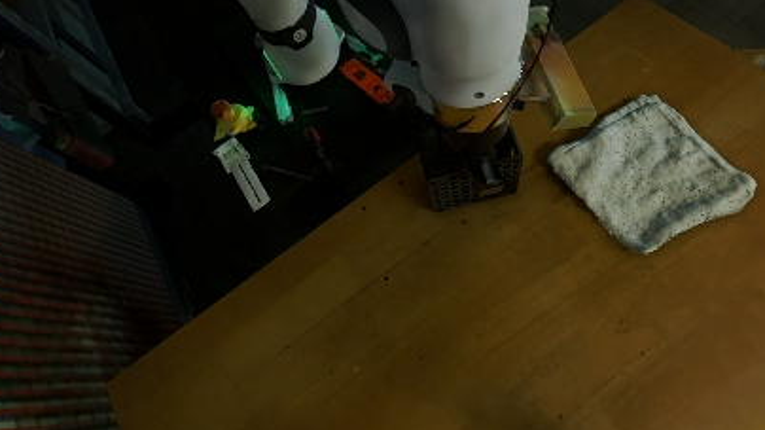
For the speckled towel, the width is 7.7 in.
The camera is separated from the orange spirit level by 33.0 in.
